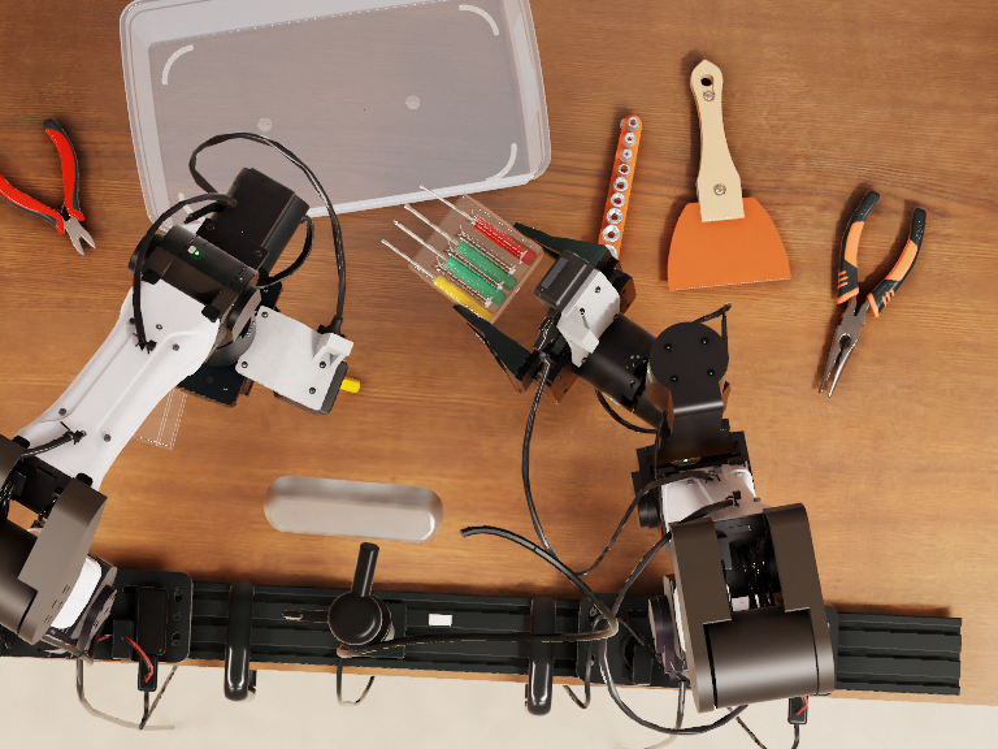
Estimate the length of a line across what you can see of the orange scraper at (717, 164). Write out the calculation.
True span ≈ 17.9 cm
Endpoints: (707, 61), (729, 284)
Span in the image = sqrt((729 - 707)^2 + (284 - 61)^2) = 224 px
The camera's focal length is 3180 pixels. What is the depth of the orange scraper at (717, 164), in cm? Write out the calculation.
Distance = focal length * true span / span in the image = 3180 * 17.9 / 224 = 254.1 cm
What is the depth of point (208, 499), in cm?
249.9
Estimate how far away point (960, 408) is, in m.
2.516
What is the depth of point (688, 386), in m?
2.247
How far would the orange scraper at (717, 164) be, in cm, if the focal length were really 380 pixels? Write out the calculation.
Distance = focal length * true span / span in the image = 380 * 17.9 / 224 = 30.4 cm
